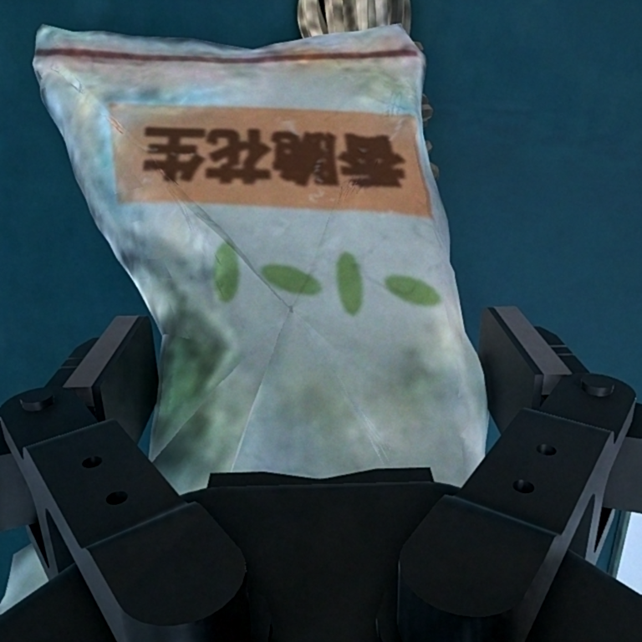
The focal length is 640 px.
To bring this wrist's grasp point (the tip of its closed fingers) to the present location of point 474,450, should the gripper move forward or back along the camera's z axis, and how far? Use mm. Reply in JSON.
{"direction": "back", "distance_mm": 19}

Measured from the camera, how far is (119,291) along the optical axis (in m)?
0.293

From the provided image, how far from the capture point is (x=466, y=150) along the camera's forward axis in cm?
27.2

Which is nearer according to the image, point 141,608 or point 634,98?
point 141,608

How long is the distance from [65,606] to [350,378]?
76mm

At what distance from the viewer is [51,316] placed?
297mm

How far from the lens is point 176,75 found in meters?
0.193

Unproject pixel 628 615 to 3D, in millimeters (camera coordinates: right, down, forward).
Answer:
(31, 30, 65)

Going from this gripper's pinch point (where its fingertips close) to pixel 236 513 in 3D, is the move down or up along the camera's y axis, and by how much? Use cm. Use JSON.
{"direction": "down", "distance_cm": 1.9}

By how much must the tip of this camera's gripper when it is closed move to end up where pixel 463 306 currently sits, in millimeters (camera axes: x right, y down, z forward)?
(67, -12, 144)

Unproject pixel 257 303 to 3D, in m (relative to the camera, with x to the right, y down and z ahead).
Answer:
(-0.014, -0.004, 0.144)

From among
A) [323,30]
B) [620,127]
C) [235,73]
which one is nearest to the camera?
[235,73]

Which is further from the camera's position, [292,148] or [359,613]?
[292,148]

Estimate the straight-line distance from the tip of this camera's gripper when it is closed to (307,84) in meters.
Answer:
0.083

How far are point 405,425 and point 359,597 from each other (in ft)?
0.207

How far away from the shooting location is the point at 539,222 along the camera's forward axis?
11.18 inches

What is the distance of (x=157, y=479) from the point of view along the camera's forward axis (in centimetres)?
7.8

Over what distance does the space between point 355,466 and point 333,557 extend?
0.055 metres

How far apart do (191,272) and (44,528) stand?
0.077 metres

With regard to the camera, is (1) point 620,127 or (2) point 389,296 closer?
(2) point 389,296

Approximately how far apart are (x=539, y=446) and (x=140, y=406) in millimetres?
87

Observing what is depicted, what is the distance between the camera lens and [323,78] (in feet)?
0.632

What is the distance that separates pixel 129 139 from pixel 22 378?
6.98 inches

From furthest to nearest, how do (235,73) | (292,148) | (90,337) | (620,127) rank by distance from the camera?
1. (90,337)
2. (620,127)
3. (235,73)
4. (292,148)

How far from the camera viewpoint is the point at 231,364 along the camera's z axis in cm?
14.4

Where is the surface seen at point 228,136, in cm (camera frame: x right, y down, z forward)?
(-2.5, -5.0, 17.5)

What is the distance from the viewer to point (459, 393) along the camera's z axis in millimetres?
137
